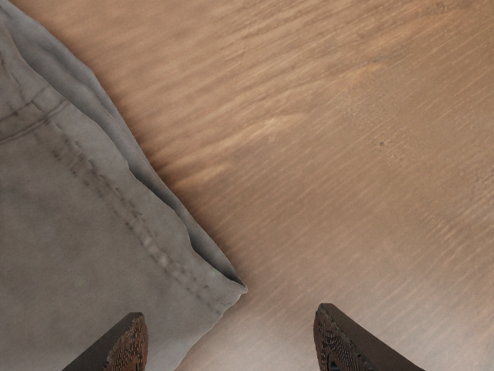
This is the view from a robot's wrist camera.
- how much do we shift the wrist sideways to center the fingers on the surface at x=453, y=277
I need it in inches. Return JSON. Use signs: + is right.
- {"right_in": 5.8}
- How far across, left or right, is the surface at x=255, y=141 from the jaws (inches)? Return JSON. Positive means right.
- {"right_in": 0.7}
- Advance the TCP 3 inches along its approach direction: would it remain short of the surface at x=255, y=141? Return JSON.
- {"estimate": true}
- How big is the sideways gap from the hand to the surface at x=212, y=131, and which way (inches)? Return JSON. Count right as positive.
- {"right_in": -0.4}
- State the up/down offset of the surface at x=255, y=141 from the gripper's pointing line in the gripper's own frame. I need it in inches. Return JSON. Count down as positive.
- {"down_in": -0.8}
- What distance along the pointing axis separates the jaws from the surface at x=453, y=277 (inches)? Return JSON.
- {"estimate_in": 3.8}
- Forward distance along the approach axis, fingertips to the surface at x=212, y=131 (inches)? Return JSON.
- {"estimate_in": 5.3}
